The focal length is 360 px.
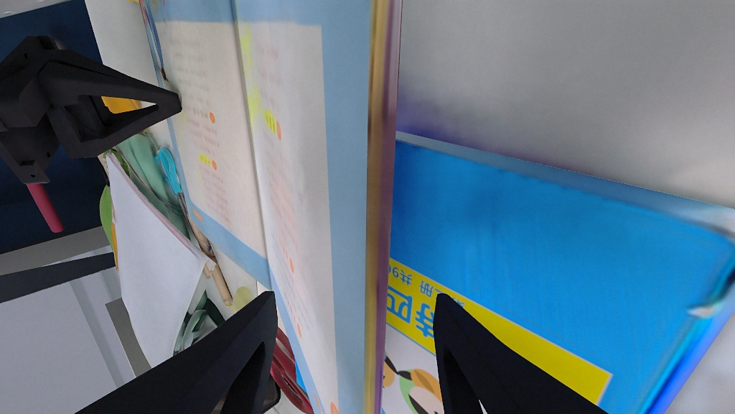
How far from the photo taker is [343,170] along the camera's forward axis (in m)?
0.09

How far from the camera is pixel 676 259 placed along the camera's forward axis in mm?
85

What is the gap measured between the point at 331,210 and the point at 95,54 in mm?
1439

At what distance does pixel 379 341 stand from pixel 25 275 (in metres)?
1.01

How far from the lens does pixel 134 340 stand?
1203 mm

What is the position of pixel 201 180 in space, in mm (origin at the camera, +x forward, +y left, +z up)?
(310, 143, 23)

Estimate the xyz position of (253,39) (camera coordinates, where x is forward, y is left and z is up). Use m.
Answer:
(0.162, 0.051, 0.075)

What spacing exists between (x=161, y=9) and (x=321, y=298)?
254mm

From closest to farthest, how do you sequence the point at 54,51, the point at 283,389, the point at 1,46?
the point at 54,51
the point at 283,389
the point at 1,46

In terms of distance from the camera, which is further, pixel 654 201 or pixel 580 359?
pixel 580 359

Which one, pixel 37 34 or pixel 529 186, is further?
pixel 37 34

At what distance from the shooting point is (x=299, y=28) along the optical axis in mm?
97

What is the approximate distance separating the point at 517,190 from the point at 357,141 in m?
0.06

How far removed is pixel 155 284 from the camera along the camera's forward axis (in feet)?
1.50

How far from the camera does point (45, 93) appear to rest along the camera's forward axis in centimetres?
23.9

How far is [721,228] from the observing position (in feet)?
0.26

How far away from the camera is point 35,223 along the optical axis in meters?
1.04

